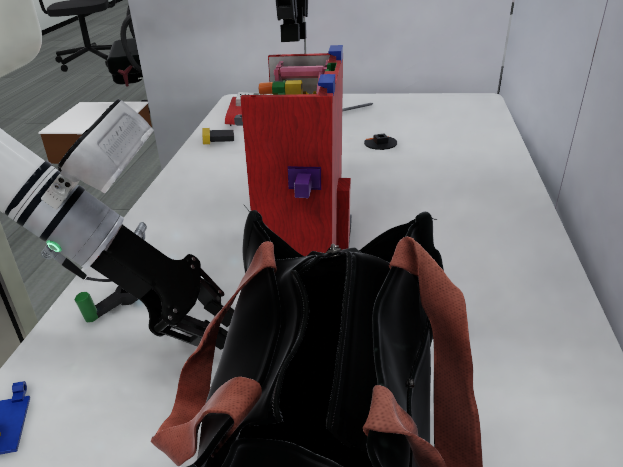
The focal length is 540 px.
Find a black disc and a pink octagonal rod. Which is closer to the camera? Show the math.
Black disc: at (375, 141), depth ~ 93.0 cm
Pink octagonal rod: at (291, 72), depth ~ 59.4 cm
Depths: 59.4 < 93.0
Answer: pink octagonal rod
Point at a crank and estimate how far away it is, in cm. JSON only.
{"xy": [109, 303], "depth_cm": 60.1}
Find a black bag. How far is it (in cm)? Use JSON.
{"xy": [315, 320], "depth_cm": 43.8}
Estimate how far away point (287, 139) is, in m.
0.517
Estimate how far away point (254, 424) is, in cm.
24.3
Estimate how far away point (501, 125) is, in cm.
95.9
